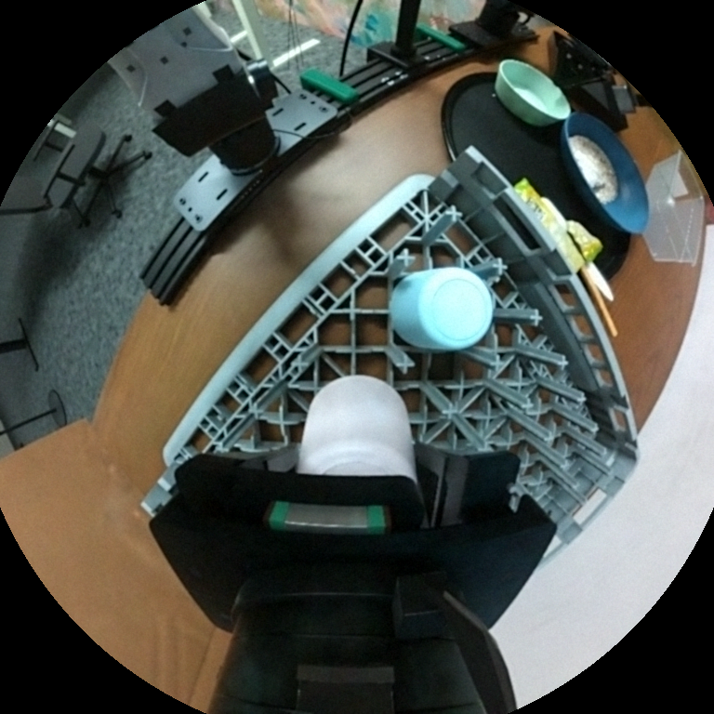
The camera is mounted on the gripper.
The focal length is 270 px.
distance from the grey dishwasher rack near column 474, row 193 to the light blue cup near column 421, row 312? Roughly is fine.

14 centimetres

Estimate the camera's range to the light brown wooden stick near column 590, row 281. Roughly is fine.

24 centimetres

Compare the depth of the light blue cup near column 421, row 312 and the blue bowl near column 621, row 219. Which is farther?

the blue bowl

Which of the grey dishwasher rack near column 474, row 193 and the point at column 297, row 628 is the camera farther from?

the grey dishwasher rack near column 474, row 193

Estimate the distance from the camera to the light green bowl near column 516, row 105. Roughly is fine.

20 centimetres

What is the depth value of the point at column 503, row 508? Roughly is fine.

7 centimetres

Quick one: depth of the point at column 349, row 361? Roughly is fine.

28 centimetres

50 centimetres — is the point at column 131, row 242 closer than that to the camera? (Y/N)

N

